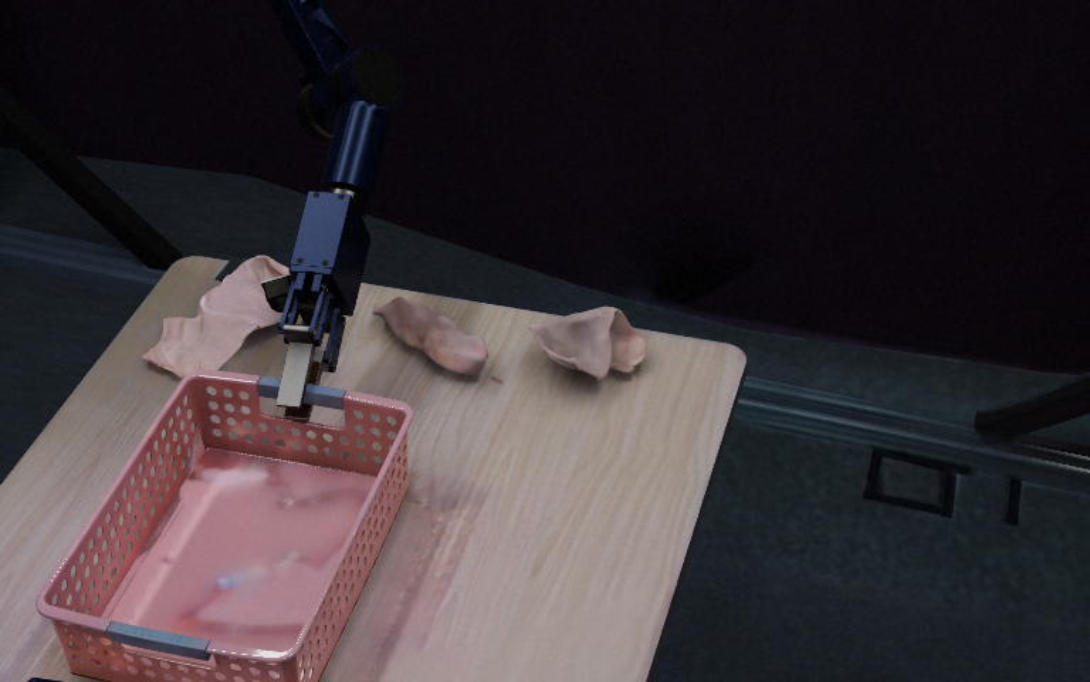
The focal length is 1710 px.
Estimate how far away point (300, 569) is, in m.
1.412
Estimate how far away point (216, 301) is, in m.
1.685
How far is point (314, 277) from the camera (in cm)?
147.8
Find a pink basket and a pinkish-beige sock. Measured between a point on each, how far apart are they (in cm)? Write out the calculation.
Pink basket: pixel (234, 601), depth ≈ 138.5 cm
Pinkish-beige sock: pixel (602, 344), depth ≈ 158.0 cm
Gap across the image ≈ 36.8 cm
Depth gap = 158.0 − 138.5 = 19.5 cm
Total distance = √(gap across the image² + depth gap²) = √(36.8² + 19.5²) = 41.6 cm
